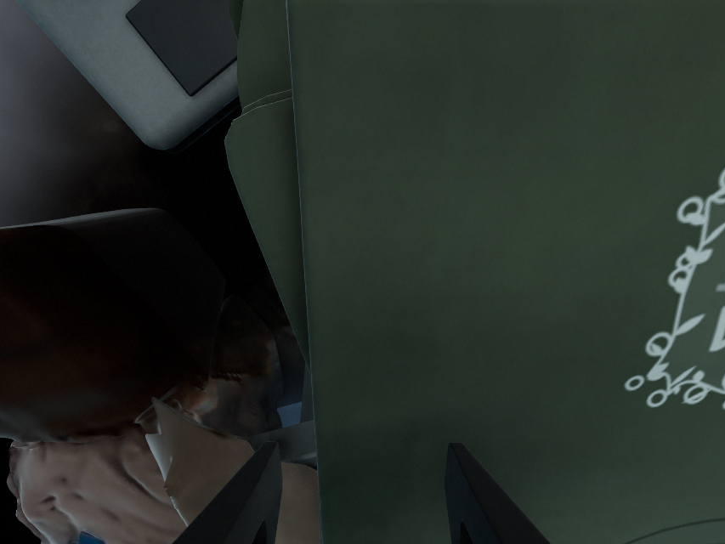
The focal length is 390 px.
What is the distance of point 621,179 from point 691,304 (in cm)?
4.4

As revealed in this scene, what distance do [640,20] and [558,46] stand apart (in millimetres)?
16

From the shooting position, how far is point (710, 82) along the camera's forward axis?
80 mm

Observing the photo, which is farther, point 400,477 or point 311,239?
point 400,477

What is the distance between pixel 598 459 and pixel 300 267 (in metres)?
0.110

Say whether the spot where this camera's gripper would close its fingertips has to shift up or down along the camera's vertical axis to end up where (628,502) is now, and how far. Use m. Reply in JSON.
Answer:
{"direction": "down", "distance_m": 0.035}

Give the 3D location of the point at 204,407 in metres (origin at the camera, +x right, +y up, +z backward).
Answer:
(-0.231, -0.198, -0.576)

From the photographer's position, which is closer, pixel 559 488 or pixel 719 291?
pixel 719 291

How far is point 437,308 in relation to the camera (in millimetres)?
96

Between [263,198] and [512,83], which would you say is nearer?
[512,83]

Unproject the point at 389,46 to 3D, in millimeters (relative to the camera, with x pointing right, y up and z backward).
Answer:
(5, 42, -73)

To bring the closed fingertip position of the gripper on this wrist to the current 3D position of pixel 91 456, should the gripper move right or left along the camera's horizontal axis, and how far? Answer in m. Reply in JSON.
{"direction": "left", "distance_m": 0.393}

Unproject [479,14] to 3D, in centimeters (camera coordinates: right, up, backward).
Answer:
(2.2, 4.7, -7.2)

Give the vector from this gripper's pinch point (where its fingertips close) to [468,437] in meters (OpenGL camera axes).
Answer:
(0.031, -0.005, -0.024)

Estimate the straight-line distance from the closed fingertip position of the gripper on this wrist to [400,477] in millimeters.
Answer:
35

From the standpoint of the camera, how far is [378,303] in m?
0.095

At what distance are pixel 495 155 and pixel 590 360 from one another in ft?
0.206

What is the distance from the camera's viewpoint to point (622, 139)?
8.3 centimetres

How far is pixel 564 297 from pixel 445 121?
0.053 m

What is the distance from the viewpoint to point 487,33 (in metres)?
0.073

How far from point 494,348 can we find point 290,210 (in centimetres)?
6.5

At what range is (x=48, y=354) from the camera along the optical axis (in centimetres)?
47.1

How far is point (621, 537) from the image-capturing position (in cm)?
14.0

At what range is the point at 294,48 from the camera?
7.2cm

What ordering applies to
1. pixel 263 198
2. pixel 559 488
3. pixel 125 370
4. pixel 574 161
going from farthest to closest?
pixel 125 370 → pixel 559 488 → pixel 263 198 → pixel 574 161

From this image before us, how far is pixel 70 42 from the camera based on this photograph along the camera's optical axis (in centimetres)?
66.4

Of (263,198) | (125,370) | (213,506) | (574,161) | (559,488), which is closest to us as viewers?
(213,506)
